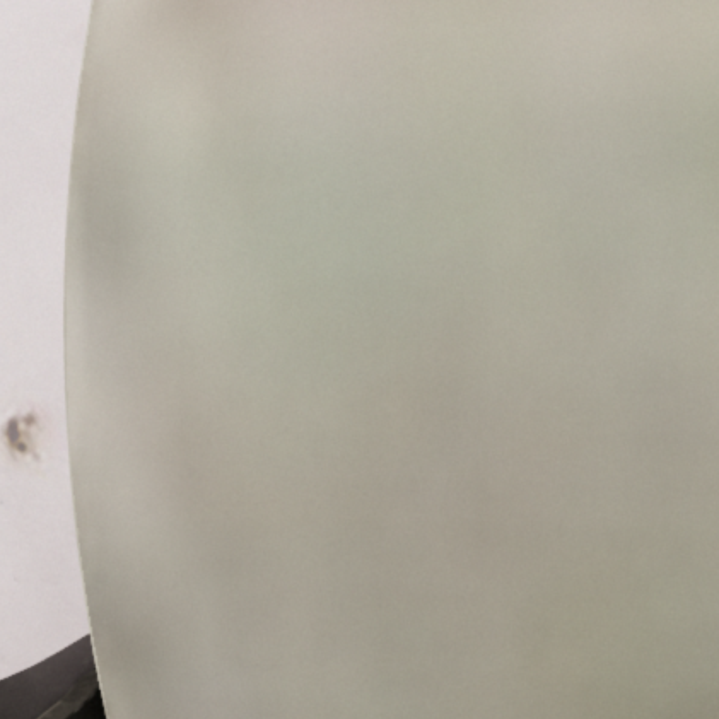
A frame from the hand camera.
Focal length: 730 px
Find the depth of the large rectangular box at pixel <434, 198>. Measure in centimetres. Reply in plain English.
That's 5.0 centimetres.

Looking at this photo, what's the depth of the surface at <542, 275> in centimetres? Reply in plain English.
I'd estimate 4.9 centimetres.

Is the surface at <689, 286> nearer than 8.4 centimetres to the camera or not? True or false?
true

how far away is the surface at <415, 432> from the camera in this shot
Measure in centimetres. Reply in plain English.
Roughly 5.1 centimetres from the viewpoint.

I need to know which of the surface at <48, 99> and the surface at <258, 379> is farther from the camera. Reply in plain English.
That's the surface at <48, 99>.

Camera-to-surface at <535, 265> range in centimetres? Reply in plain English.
That's 4.9 centimetres.

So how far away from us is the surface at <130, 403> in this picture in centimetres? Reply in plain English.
Its depth is about 5.6 centimetres.

